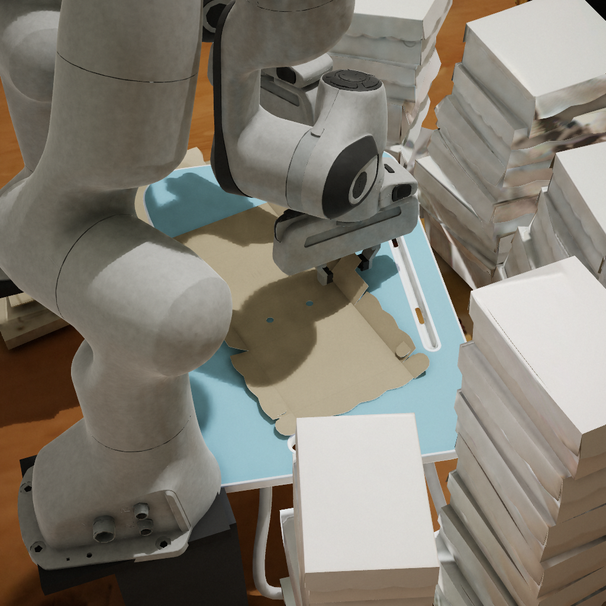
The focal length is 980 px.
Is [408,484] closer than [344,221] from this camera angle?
Yes

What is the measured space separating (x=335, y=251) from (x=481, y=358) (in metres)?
0.36

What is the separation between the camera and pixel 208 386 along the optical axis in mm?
1206

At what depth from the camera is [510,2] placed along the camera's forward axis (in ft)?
7.59

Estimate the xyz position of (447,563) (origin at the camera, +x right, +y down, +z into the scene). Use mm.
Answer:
(171, 308, 1156)

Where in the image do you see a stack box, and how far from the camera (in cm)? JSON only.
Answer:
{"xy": [492, 220], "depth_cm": 148.8}

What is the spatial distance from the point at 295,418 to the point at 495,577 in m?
0.29

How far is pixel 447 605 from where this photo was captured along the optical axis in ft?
3.90

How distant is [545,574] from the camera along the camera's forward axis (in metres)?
0.95

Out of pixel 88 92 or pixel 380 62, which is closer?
pixel 88 92

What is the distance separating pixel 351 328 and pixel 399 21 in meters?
0.50

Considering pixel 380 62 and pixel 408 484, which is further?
pixel 380 62

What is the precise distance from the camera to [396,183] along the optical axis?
1.21 metres

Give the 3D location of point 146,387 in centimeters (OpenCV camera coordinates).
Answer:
(-14.1, 7.6, 87.9)

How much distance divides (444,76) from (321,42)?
4.131 feet

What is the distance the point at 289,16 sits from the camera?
874 millimetres

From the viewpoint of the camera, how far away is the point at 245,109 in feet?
3.47

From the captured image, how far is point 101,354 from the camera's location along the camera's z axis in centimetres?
82.8
